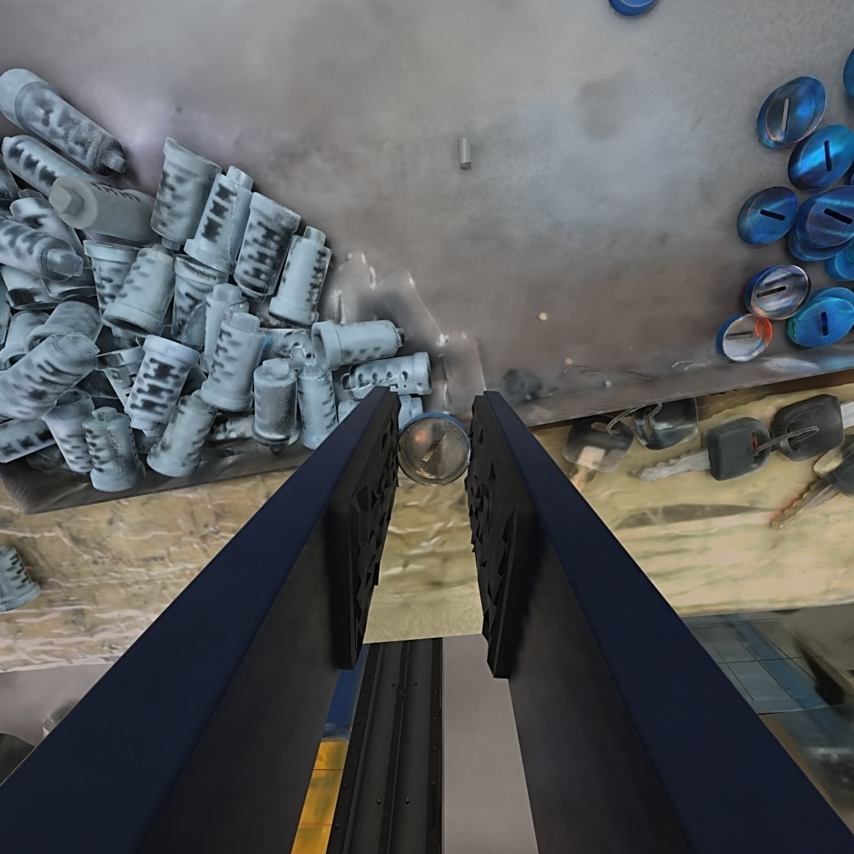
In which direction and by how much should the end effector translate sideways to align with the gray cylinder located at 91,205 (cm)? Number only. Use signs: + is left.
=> +10.5
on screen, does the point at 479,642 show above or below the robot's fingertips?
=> Below.
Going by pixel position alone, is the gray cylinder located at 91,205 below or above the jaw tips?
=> Above.
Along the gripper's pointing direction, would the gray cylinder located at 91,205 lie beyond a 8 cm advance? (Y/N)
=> N.
